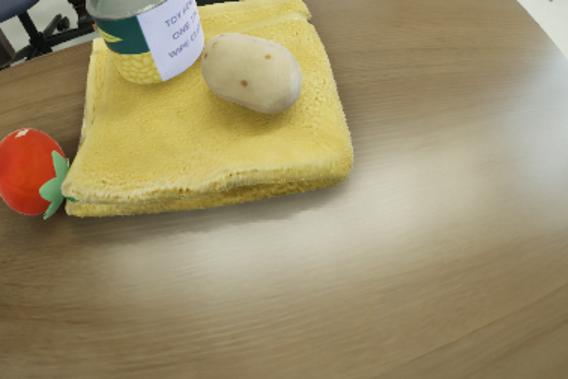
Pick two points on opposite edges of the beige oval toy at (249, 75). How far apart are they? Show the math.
True size ≈ 3.5 cm
Opposite edges: (240, 104), (262, 39)
Size in the image = sqrt((262 - 240)^2 + (104 - 39)^2) = 69 px
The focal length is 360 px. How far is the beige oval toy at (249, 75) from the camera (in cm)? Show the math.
Distance = focal length * true size / size in the image = 360 * 3.5 / 69 = 18.3 cm
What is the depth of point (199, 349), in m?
0.156
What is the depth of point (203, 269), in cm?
17.7
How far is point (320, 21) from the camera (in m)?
0.282
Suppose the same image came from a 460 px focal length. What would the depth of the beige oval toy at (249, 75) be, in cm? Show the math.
Distance = focal length * true size / size in the image = 460 * 3.5 / 69 = 23.3 cm
